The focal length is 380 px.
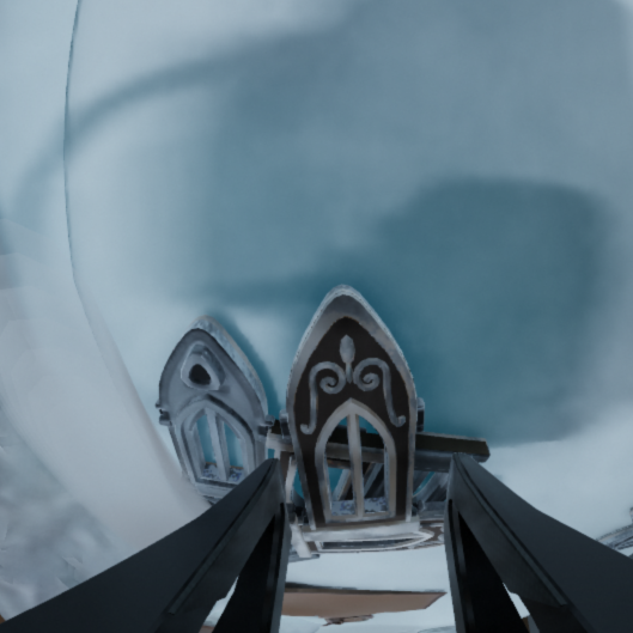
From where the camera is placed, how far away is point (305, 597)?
8.92 inches

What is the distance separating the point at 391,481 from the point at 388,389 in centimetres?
2.9

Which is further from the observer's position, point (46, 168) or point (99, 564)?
point (99, 564)

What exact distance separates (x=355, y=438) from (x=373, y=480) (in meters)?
0.038

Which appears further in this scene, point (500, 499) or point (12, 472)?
point (12, 472)

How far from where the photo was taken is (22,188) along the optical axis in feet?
0.237

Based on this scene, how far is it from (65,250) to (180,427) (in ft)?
0.195

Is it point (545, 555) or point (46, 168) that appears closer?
point (545, 555)

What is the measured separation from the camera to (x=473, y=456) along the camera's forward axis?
0.105 m

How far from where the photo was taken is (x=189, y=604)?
38mm

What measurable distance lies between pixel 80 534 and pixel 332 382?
174 millimetres

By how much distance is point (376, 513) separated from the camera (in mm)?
98

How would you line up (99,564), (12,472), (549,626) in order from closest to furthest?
(549,626) → (12,472) → (99,564)

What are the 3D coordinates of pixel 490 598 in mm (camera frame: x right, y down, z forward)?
(38, 63, 61)

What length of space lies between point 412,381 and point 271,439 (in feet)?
0.143

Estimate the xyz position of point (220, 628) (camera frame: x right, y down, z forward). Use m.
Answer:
(-0.023, 0.070, 0.063)

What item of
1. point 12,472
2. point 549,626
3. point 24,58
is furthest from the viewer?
point 12,472

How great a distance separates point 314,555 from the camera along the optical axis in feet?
0.509

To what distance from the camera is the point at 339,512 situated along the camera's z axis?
100 millimetres

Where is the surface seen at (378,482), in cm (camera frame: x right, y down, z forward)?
(2.0, 5.5, 11.6)

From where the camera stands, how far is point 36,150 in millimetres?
67

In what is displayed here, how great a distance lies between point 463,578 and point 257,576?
0.049 m

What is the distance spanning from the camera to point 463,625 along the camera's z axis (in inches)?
2.31
